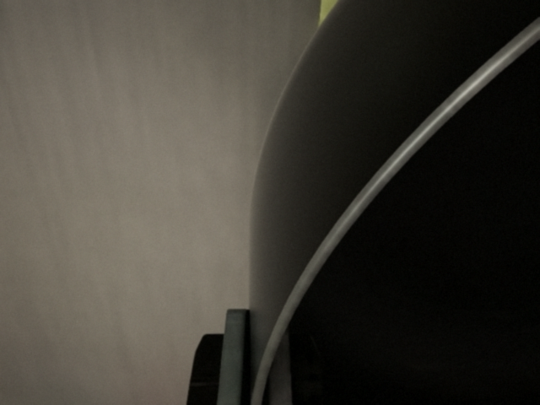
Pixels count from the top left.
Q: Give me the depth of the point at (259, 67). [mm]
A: The camera is 186mm from the point at (259, 67).
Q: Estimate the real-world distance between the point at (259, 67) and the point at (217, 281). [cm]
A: Close to 11.2cm.
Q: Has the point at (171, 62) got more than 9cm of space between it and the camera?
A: Yes.
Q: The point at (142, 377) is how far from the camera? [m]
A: About 0.290m from the camera.
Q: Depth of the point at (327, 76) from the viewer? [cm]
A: Somewhere near 10.1cm.
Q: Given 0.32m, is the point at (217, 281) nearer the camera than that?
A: Yes.
